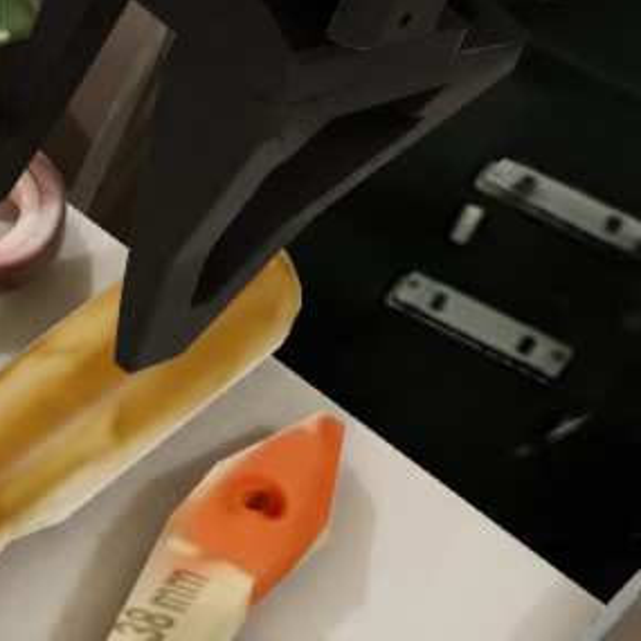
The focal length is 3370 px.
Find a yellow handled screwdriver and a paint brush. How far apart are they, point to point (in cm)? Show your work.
Yellow handled screwdriver: pixel (19, 473), depth: about 58.0 cm
Paint brush: pixel (291, 471), depth: about 59.5 cm
Difference in the image plane: about 4.8 cm
Depth difference = 59.5 - 58.0 = 1.5 cm
Total distance = sqrt(difference in the image plane^2 + depth difference^2) = sqrt(4.8^2 + 1.5^2) = 5.0 cm
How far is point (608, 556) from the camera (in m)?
1.40
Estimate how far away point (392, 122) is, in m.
0.53
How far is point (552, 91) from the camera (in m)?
1.54
